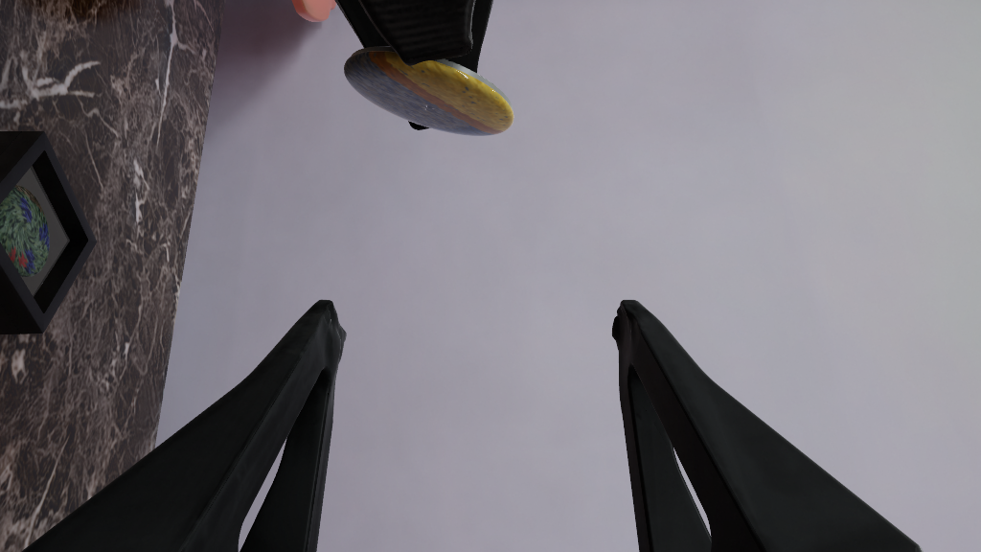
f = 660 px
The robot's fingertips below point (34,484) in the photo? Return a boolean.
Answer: false
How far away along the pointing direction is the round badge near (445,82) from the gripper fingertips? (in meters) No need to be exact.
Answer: about 0.04 meters
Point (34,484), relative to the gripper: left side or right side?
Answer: left
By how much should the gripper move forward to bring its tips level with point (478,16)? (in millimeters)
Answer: about 92 millimeters
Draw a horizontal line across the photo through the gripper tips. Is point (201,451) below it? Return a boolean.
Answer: true
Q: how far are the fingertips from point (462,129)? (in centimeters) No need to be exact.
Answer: about 6 centimeters
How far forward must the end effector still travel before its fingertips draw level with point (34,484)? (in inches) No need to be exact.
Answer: about 3 inches
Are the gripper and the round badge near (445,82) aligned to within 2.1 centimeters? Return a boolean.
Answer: false
